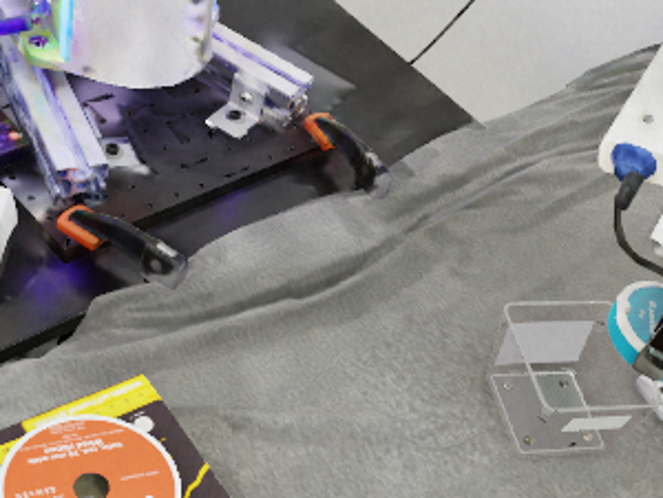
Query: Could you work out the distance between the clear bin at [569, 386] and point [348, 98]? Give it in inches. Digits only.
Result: 14.6
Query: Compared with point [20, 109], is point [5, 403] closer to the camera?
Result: yes
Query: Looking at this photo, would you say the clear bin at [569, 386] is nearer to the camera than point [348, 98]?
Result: yes
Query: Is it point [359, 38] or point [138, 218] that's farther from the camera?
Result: point [359, 38]
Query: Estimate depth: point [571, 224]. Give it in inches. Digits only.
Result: 40.8
